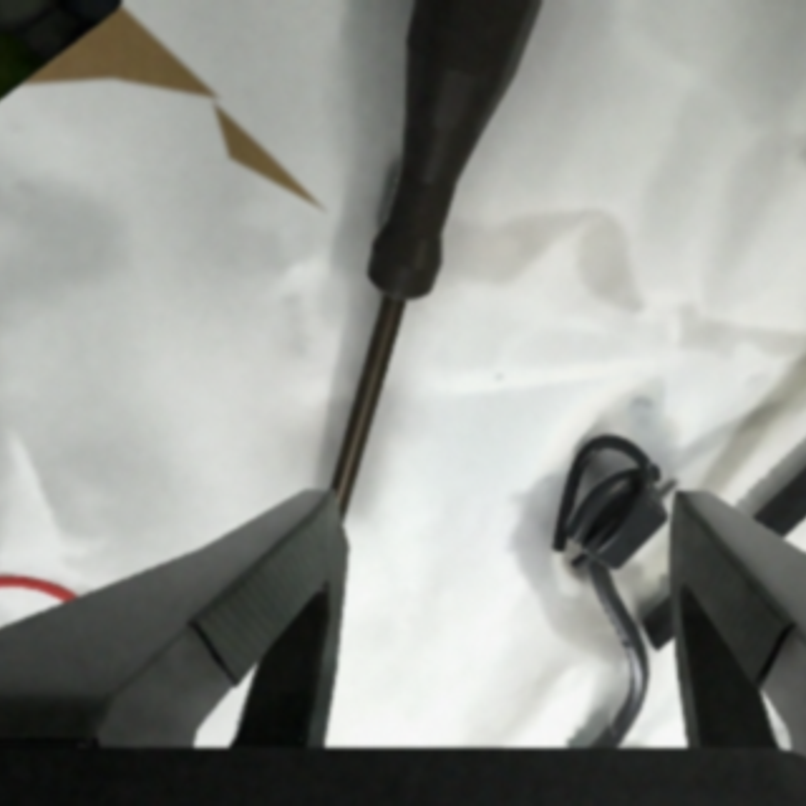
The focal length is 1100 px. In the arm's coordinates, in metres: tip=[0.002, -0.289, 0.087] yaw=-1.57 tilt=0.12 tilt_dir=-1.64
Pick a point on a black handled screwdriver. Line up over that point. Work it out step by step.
Black handled screwdriver: at (449, 46)
Spot straight below the gripper: (457, 248)
Error right in the picture: about -0.002 m
Error up in the picture: about 0.049 m
Picture right, in the arm's axes = (cos(yaw), sin(yaw)) = (cos(-1.57), sin(-1.57)) = (0.001, -1.000)
Picture up, in the arm's axes = (-sin(yaw), cos(yaw)) = (1.000, 0.001)
Move = error right * picture right + error up * picture up = -0.002 * (0.001, -1.000) + 0.049 * (1.000, 0.001) = (0.049, 0.002) m
New position = tip + move = (0.002, -0.289) + (0.049, 0.002) = (0.051, -0.287) m
Distance to move = sqrt(0.049^2 + 0.002^2) = 0.049 m
Lined up already (within 0.02 m)? 0.049 >= 0.02, so no
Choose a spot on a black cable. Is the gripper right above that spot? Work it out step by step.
Black cable: at (615, 497)
Spot straight below the gripper: (457, 248)
Error right in the picture: about 0.038 m
Error up in the picture: about -0.066 m
Picture right, in the arm's axes = (cos(yaw), sin(yaw)) = (cos(-1.57), sin(-1.57)) = (0.001, -1.000)
Picture up, in the arm's axes = (-sin(yaw), cos(yaw)) = (1.000, 0.001)
Move = error right * picture right + error up * picture up = 0.038 * (0.001, -1.000) + (-0.066) * (1.000, 0.001) = (-0.066, -0.038) m
New position = tip + move = (0.002, -0.289) + (-0.066, -0.038) = (-0.064, -0.327) m
Distance to move = sqrt((-0.066)^2 + (-0.038)^2) = 0.076 m
Lined up (within 0.02 m)? 0.076 >= 0.02, so no
